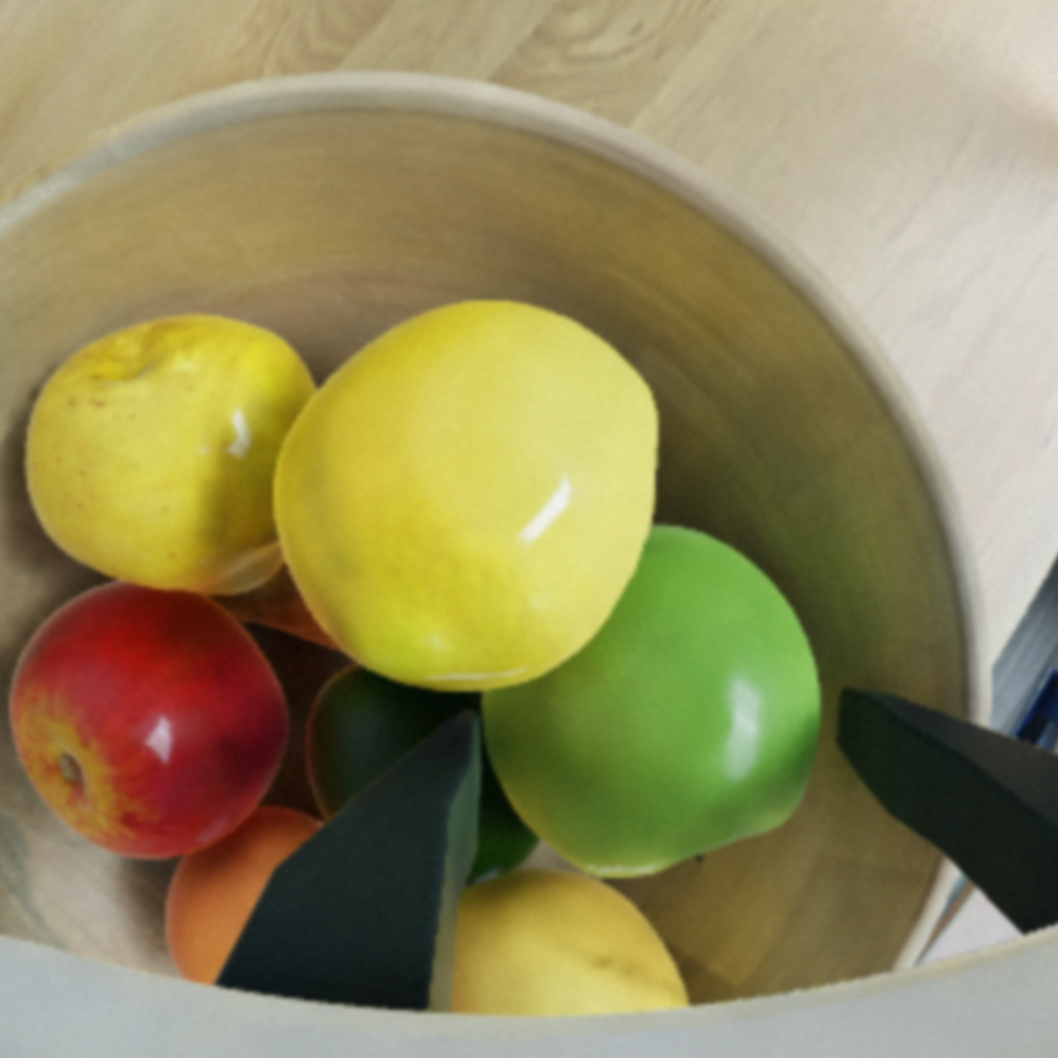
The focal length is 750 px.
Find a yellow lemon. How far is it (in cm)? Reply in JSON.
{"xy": [527, 500], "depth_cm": 11.0}
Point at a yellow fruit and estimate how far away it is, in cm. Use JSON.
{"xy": [181, 476], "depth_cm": 13.7}
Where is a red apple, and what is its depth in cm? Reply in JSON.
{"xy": [97, 707], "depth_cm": 14.9}
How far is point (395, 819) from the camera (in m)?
0.10
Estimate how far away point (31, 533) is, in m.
0.19
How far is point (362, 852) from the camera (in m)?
0.09
